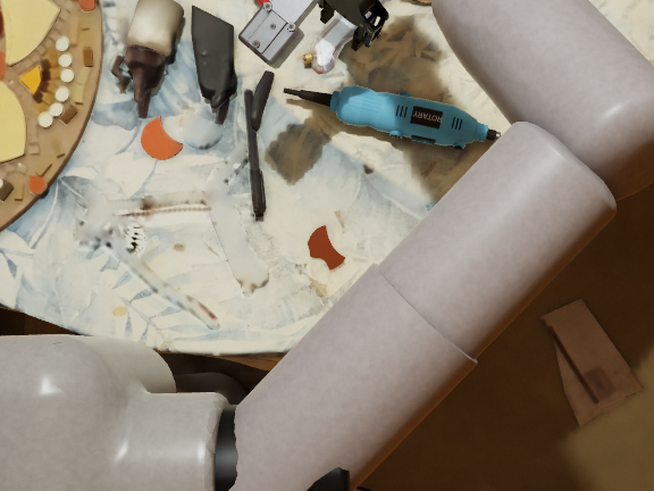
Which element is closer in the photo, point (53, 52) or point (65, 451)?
point (65, 451)

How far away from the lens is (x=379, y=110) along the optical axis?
1001 mm

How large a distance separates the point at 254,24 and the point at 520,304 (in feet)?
1.322

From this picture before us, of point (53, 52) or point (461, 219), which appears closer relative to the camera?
point (461, 219)

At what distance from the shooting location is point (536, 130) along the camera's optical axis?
0.541 m

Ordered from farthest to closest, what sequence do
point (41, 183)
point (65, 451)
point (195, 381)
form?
point (195, 381) → point (41, 183) → point (65, 451)

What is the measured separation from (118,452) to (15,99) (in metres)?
0.632

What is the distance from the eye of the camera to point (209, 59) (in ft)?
3.423

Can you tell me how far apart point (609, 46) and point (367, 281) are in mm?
199

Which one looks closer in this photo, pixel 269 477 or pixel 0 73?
pixel 269 477

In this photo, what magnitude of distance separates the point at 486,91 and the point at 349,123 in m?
0.423

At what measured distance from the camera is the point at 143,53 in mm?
1038

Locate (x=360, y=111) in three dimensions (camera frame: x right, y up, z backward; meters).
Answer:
(0.036, 0.145, -1.004)

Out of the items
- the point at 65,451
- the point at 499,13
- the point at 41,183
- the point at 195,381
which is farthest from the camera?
the point at 195,381

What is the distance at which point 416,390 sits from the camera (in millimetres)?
543

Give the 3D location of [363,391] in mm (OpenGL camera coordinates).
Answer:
(22, -85, -539)

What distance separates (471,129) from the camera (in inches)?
39.31

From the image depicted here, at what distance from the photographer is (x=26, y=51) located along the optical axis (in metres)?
1.066

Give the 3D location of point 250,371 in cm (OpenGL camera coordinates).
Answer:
(-12.8, -20.9, -153.9)

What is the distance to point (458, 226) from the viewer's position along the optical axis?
540 mm

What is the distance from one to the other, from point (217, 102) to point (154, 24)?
109mm

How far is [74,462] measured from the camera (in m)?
0.537

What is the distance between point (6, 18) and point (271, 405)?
0.718 meters
